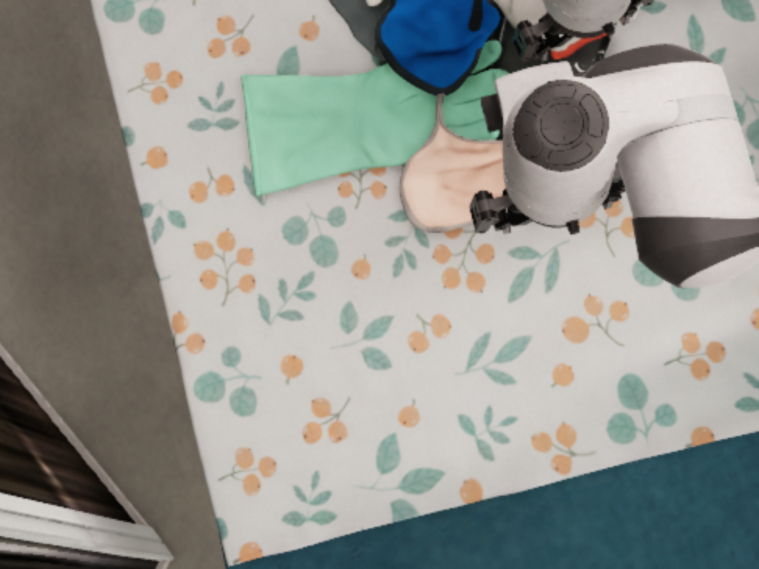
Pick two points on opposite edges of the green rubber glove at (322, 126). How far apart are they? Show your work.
True span ≈ 20.2 cm
Edges: (246, 135), (435, 114)
Span in the image = √((435 − 246)² + (135 − 114)²) = 190 px
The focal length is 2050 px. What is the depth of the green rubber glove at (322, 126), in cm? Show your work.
Distance from the camera = focal length × true span / span in the image = 2050 × 20.2 / 190 = 217.9 cm
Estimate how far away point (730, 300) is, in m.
2.090
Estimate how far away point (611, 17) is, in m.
1.945
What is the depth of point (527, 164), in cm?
151.6
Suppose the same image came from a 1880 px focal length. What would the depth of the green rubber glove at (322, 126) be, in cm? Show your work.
Distance from the camera = focal length × true span / span in the image = 1880 × 20.2 / 190 = 199.9 cm
